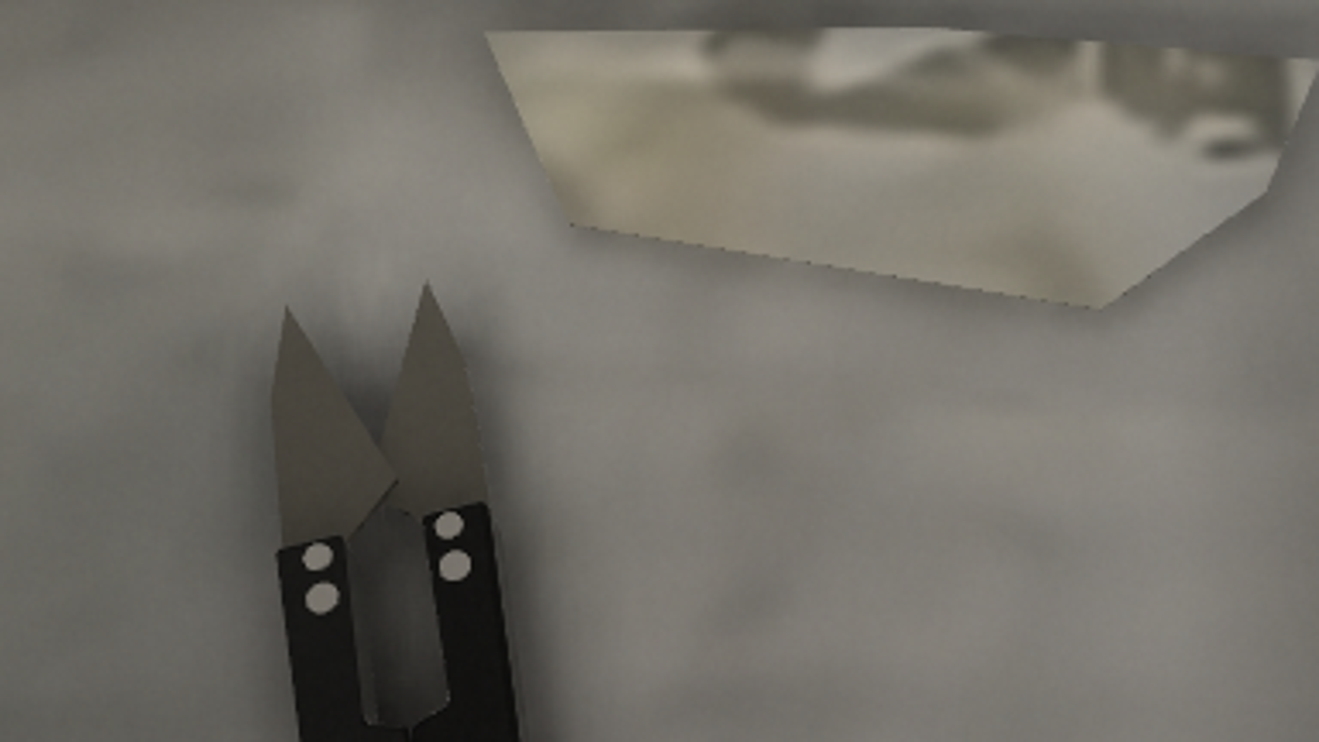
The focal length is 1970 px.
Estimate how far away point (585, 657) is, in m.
0.230
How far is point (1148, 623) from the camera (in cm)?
23.0
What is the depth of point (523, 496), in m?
0.241
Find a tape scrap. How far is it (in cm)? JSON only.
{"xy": [736, 145], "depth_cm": 26.4}
